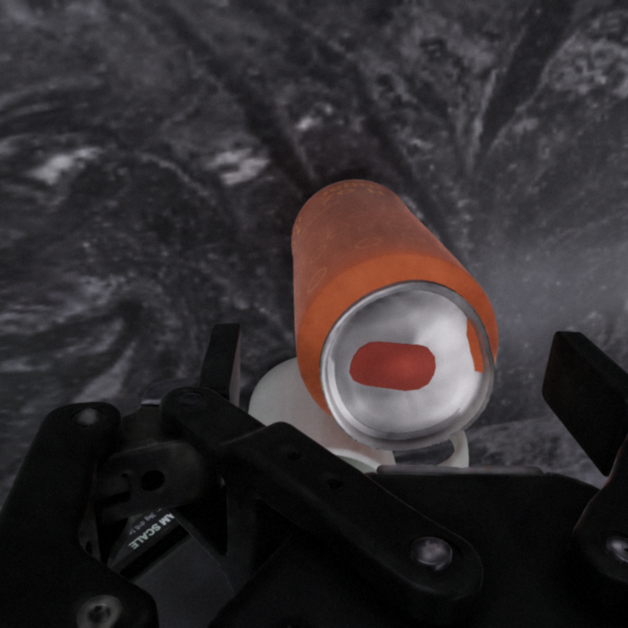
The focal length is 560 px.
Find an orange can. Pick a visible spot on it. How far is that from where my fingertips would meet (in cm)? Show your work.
Where the fingertips would meet: at (387, 336), depth ≈ 17.1 cm
Orange can: at (369, 335), depth ≈ 15.9 cm
Forward = object depth - fingertip depth = 15.9 - 17.1 = -1.2 cm
Right of the fingertips ≈ -0.7 cm
Down from the fingertips ≈ -0.1 cm
Straight-line distance = √(forward² + right² + down²) = √((-1.2)² + (-0.7)² + (-0.1)²) = 1.4 cm
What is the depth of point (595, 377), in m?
0.13
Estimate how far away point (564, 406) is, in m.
0.15
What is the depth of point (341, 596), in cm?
7.3
